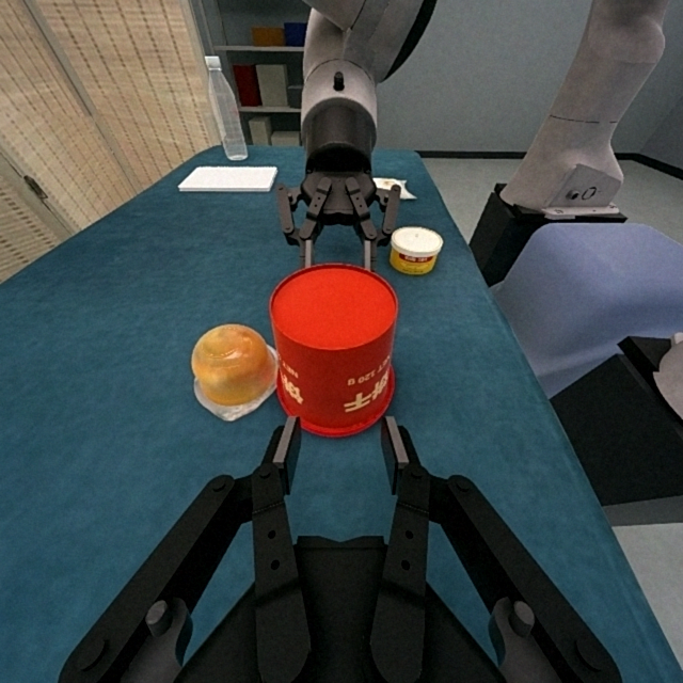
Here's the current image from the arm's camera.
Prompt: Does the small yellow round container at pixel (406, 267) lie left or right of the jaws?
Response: Right

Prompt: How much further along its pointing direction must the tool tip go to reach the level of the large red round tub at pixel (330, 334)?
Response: 1.1 in

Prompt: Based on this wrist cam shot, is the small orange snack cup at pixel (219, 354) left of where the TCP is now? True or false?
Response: True

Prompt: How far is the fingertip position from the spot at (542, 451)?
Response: 7.6 in

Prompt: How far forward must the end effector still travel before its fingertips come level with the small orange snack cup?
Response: 2.9 in

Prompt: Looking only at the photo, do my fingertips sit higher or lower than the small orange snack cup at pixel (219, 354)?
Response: Lower

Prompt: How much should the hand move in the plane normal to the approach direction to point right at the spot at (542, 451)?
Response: Right by 7.0 in, then down by 2.4 in

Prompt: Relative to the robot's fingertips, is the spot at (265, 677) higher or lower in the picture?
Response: Lower

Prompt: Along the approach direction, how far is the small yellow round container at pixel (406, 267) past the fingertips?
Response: 10.5 in

